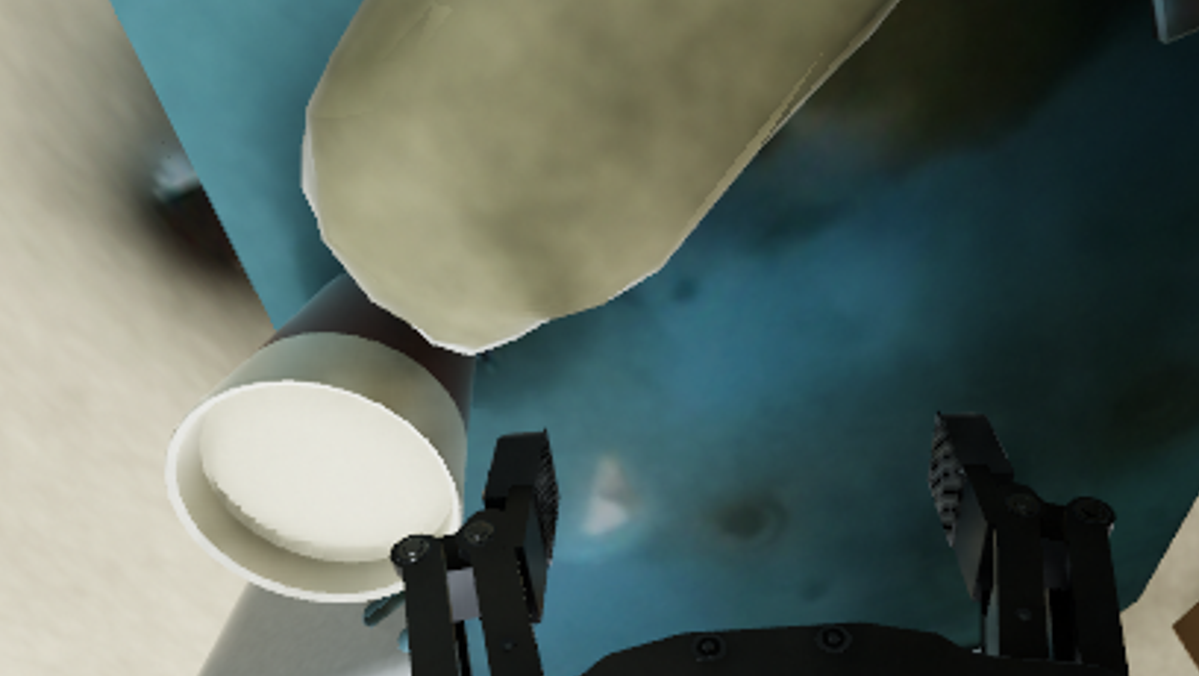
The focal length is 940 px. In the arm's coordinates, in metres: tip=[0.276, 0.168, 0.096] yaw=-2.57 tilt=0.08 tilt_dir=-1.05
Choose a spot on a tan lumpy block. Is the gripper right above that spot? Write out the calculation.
Tan lumpy block: pixel (465, 210)
Going straight down, the gripper lands at: (715, 240)
Offset right in the picture: about -0.048 m
Offset up in the picture: about 0.039 m
Picture right, in the arm's axes = (cos(yaw), sin(yaw)) = (cos(-2.57), sin(-2.57)) = (-0.841, -0.541)
Picture up, in the arm's axes = (-sin(yaw), cos(yaw)) = (0.541, -0.841)
Move = offset right * picture right + offset up * picture up = -0.048 * (-0.841, -0.541) + 0.039 * (0.541, -0.841) = (0.061, -0.007) m
Target = tip + move = (0.276, 0.168) + (0.061, -0.007) = (0.337, 0.161) m
Length of the move = sqrt(0.061^2 + (-0.007)^2) = 0.061 m
Lined up (within 0.02 m)? 0.061 >= 0.02, so no
